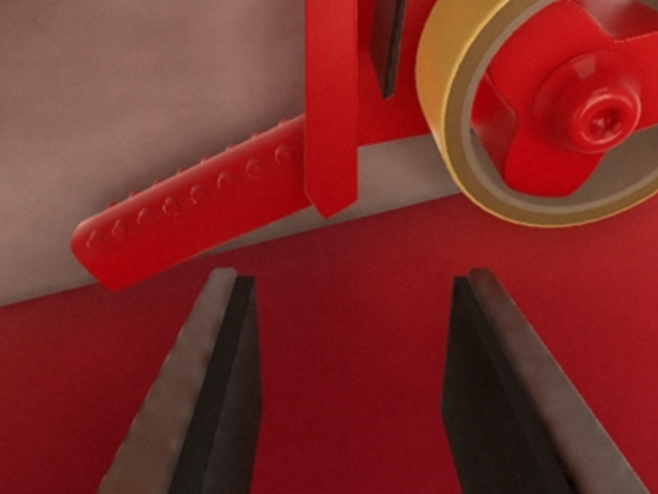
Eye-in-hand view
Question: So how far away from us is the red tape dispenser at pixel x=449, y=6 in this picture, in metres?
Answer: Estimated at 0.167 m.

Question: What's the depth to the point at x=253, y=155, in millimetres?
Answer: Roughly 181 mm.

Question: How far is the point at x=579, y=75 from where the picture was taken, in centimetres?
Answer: Maybe 15.3 cm.

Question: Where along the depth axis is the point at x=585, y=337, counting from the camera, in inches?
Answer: The depth is 6.3 in.

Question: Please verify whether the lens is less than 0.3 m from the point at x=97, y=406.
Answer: yes

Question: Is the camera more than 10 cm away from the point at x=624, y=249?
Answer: yes

